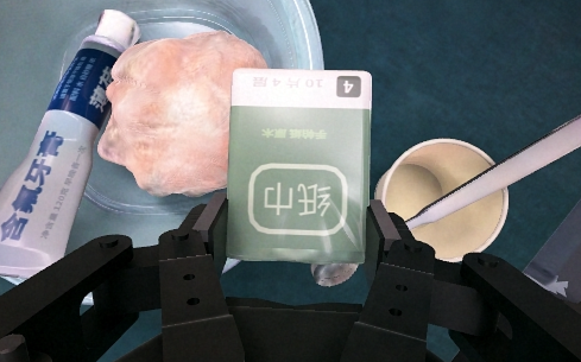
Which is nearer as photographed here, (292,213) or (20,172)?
(292,213)

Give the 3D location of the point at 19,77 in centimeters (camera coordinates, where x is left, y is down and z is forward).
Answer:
(20.6, -7.9, 30.0)

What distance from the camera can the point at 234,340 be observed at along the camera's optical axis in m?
0.06

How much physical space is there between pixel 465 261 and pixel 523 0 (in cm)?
30.1

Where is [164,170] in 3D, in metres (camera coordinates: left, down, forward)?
(0.077, -0.007, 0.241)

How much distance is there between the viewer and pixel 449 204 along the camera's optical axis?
22.6 cm

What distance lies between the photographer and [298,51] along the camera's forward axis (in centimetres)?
23.1

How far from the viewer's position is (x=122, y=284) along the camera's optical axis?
0.11 m

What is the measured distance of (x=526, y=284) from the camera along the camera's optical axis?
0.318 feet

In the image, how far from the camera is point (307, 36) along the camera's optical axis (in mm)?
228

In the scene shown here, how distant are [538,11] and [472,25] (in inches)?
2.07

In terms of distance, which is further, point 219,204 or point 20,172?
point 20,172

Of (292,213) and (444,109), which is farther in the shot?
(444,109)

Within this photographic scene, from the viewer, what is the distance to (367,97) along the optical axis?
14.6 centimetres

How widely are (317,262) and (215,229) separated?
0.135 ft

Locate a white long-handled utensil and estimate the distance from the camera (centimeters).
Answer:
[459, 199], 22.6 centimeters

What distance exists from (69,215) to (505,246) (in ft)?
1.04

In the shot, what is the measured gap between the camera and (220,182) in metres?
0.26
